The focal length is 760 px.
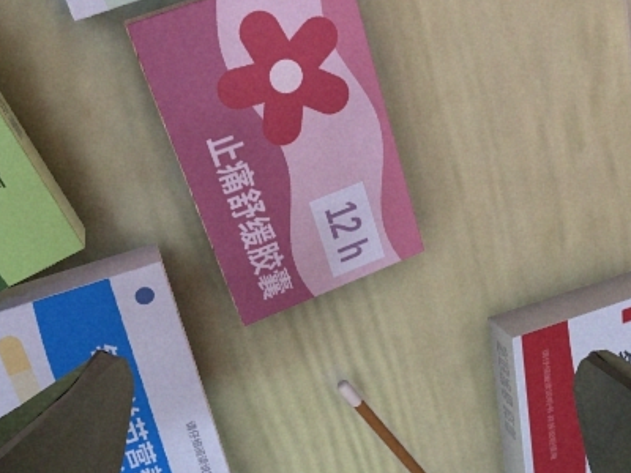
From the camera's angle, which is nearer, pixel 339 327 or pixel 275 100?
pixel 275 100

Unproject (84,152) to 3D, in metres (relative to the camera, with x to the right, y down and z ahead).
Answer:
(-0.074, -0.027, 0.244)

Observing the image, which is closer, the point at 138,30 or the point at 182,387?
the point at 138,30

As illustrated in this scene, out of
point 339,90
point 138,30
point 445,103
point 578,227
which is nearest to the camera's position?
point 138,30

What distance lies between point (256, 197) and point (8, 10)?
9.2cm

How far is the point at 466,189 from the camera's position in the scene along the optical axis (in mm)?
287

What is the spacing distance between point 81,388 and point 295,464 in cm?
19.9

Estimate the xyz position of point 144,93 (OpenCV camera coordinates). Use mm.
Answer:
(-55, -46, 244)

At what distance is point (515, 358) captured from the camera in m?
0.294

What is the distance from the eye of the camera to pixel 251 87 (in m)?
0.232

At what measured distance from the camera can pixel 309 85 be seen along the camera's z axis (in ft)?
0.778

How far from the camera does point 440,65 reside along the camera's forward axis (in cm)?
26.9

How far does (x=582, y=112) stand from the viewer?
0.291 metres

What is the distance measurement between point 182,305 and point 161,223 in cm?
3.1

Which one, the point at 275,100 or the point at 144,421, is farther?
the point at 144,421

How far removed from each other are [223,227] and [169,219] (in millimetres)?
25

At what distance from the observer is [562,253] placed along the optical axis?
309mm

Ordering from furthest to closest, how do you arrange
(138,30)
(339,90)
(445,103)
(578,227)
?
(578,227)
(445,103)
(339,90)
(138,30)

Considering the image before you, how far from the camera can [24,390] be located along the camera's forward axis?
0.244m

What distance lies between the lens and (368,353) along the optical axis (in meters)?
0.298

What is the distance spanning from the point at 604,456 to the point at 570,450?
201 millimetres

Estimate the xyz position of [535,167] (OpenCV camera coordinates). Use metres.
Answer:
(0.086, -0.027, 0.293)

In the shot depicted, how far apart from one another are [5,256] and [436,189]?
0.492ft
